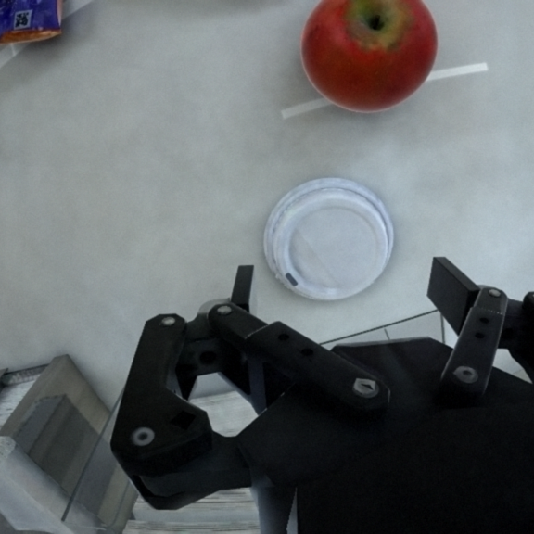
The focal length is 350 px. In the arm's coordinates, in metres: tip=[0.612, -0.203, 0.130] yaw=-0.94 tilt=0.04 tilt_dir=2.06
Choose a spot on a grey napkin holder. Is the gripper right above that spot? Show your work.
Grey napkin holder: at (65, 415)
Spot straight below the gripper: (328, 230)
Offset right in the picture ≈ -0.236 m
Offset up in the picture ≈ -0.155 m
Picture right, in the arm's axes = (cos(yaw), sin(yaw)) = (cos(-0.94), sin(-0.94)) = (0.590, -0.808)
Picture up, in the arm's axes = (-sin(yaw), cos(yaw)) = (0.808, 0.590)
Move = offset right · picture right + offset up · picture up = -0.236 · (0.590, -0.808) + (-0.155) · (0.808, 0.590) = (-0.264, 0.099) m
Target = tip + move = (0.612, -0.203) + (-0.264, 0.099) = (0.348, -0.104) m
Length of the move = √((-0.264)² + 0.099²) = 0.282 m
Lined up (within 0.02 m)? 0.282 ≥ 0.02, so no
